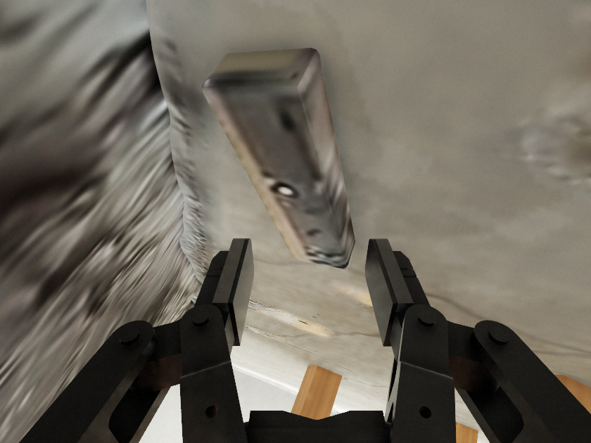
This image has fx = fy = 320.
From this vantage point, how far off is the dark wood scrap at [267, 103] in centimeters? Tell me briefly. Roughly 8.2 cm.
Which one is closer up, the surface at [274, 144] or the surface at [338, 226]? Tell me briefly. I'd say the surface at [274, 144].
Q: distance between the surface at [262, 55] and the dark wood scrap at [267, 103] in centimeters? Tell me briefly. The distance is about 1.6 cm.
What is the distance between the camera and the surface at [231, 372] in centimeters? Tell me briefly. Looks like 7.6 cm.
